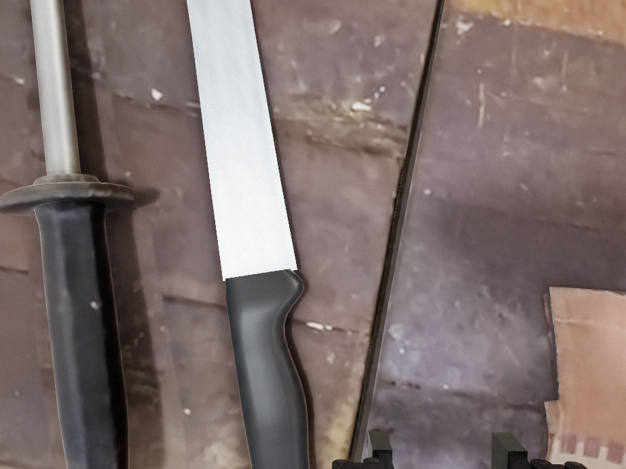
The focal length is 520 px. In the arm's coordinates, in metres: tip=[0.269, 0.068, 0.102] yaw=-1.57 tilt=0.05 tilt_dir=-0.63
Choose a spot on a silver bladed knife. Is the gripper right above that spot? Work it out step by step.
Silver bladed knife: at (248, 263)
Spot straight below the gripper: (414, 417)
Error right in the image ≈ -0.077 m
Error up in the image ≈ 0.070 m
Image right, in the arm's axes = (cos(yaw), sin(yaw)) = (cos(-1.57), sin(-1.57)) = (0.001, -1.000)
Image up, in the arm's axes = (-sin(yaw), cos(yaw)) = (1.000, 0.001)
Move = error right × image right + error up × image up = -0.077 × (0.001, -1.000) + 0.070 × (1.000, 0.001) = (0.070, 0.077) m
New position = tip + move = (0.269, 0.068) + (0.070, 0.077) = (0.339, 0.145) m
Distance to move = √(0.070² + 0.077²) = 0.104 m
Lined up (within 0.02 m)? 0.104 ≥ 0.02, so no
